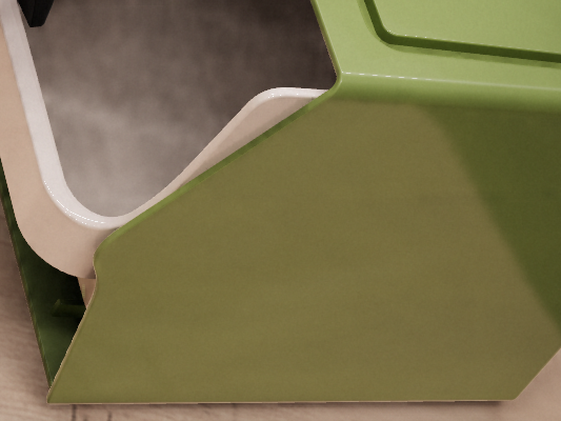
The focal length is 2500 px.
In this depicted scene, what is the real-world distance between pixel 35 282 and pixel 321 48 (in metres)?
0.131

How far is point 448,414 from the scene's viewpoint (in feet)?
2.158

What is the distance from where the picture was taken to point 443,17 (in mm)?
546

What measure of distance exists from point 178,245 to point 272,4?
0.543ft

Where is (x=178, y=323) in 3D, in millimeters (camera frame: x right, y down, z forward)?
(-24, 26, 581)

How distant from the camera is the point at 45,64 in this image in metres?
0.649

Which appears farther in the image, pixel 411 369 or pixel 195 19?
pixel 195 19

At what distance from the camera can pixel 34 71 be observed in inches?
22.36

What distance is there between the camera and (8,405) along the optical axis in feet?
1.938

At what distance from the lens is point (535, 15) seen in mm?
561

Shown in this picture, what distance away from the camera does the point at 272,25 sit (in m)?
0.699

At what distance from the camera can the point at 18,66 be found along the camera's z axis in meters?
0.567

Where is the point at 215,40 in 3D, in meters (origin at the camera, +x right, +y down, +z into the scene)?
(-0.018, -0.047, 0.685)

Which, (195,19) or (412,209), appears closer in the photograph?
(412,209)

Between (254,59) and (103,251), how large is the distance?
15.2 cm

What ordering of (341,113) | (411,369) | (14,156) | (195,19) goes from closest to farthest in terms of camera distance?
(341,113) → (14,156) → (411,369) → (195,19)

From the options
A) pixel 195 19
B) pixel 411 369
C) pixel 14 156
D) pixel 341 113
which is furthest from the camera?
pixel 195 19

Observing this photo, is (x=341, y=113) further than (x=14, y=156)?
No

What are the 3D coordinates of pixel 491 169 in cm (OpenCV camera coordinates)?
(4.7, -0.9, 56.3)

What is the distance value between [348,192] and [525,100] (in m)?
0.044

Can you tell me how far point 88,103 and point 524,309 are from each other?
12.5 cm

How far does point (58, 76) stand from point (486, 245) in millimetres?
128

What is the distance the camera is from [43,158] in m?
0.553
